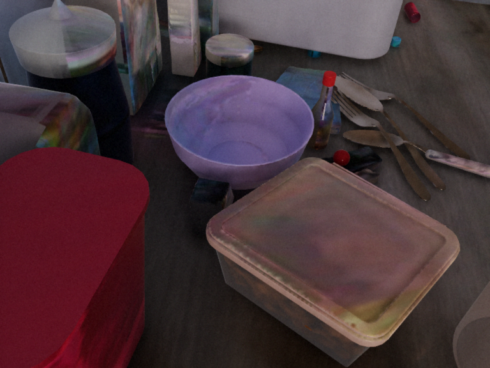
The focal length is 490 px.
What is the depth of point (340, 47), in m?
0.68
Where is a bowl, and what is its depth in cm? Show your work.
Pixel: (275, 119)
Edge pixels: (167, 104), (303, 153)
Span in the image = sqrt((303 - 167)^2 + (153 - 104)^2) = 145 px
True span ≈ 14.7 cm
Distance = focal length * true span / span in the image = 490 * 14.7 / 145 = 49.7 cm
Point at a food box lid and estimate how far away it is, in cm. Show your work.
Pixel: (326, 252)
Edge pixels: (257, 188), (421, 298)
Span in the image = sqrt((421 - 257)^2 + (298 - 188)^2) = 197 px
True span ≈ 14.8 cm
Distance = focal length * true span / span in the image = 490 * 14.8 / 197 = 36.8 cm
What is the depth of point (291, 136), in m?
0.52
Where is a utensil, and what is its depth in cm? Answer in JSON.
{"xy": [450, 160], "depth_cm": 53.6}
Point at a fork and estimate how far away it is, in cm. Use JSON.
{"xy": [365, 119], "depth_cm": 58.5}
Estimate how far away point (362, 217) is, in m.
0.38
